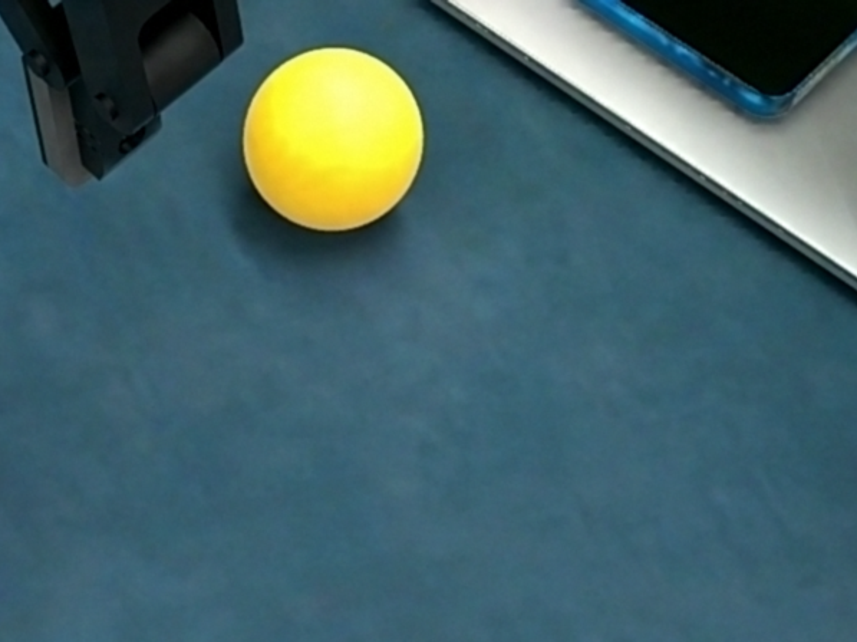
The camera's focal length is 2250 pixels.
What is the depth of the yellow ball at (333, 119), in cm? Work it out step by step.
Actual span ≈ 5.0 cm
Edges: (333, 48), (333, 229)
Apparent span = 229 - 48 = 181 px
Depth = focal length · actual span / apparent span = 2250 · 5.0 / 181 = 62.2 cm
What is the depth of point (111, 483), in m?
0.60
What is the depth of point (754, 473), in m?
0.63
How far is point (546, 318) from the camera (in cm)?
64.9
